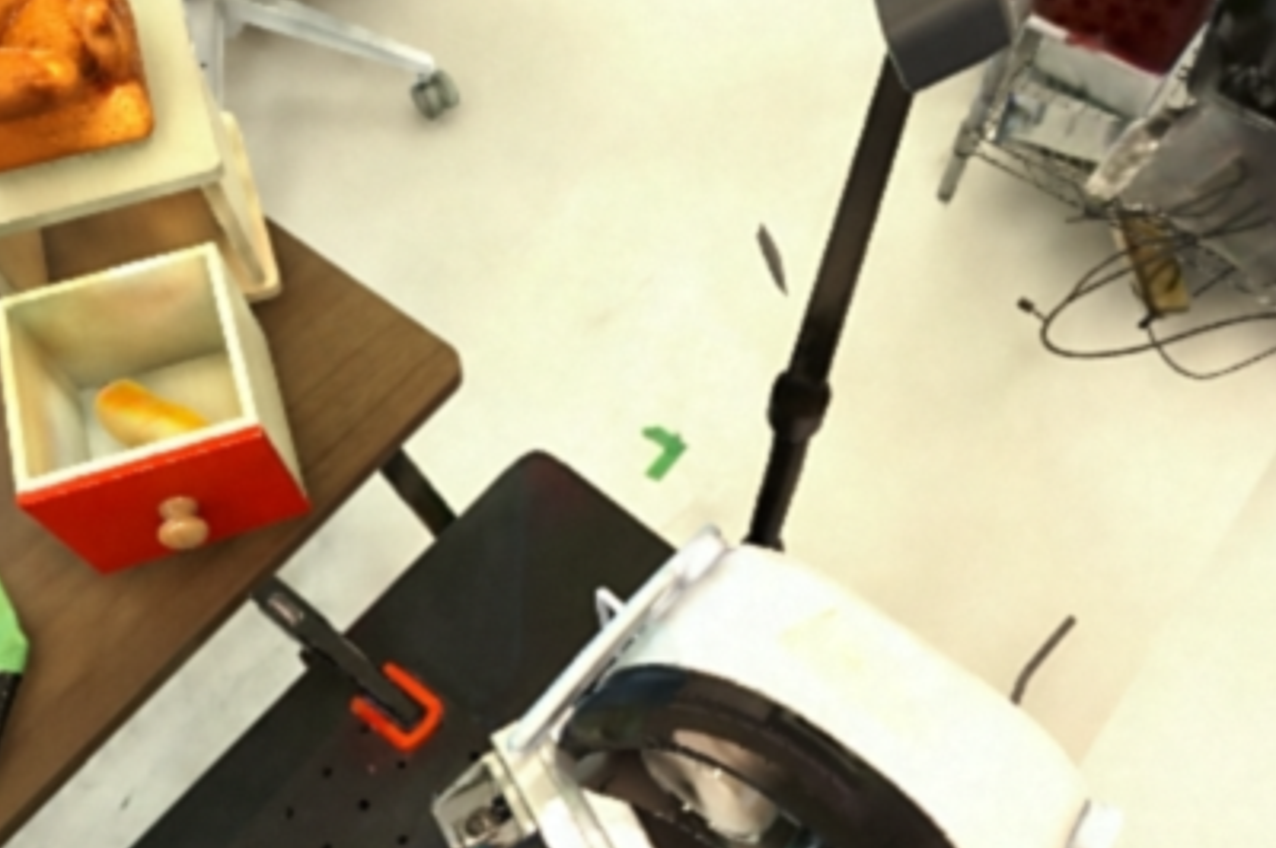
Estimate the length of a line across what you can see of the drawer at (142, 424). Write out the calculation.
Real size ≈ 15.1 cm
Opposite edges: (101, 271), (176, 550)
Apparent size = √((176 - 101)² + (550 - 271)²) = 289 px
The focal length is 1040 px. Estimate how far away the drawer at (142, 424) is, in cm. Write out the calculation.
Depth = focal length · real size / apparent size = 1040 · 15.1 / 289 = 54.3 cm
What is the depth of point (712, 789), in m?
0.371
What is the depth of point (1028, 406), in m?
1.433
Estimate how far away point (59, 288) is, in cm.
52.8
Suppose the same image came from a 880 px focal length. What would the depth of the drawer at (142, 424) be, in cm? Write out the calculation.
Depth = focal length · real size / apparent size = 880 · 15.1 / 289 = 46.0 cm
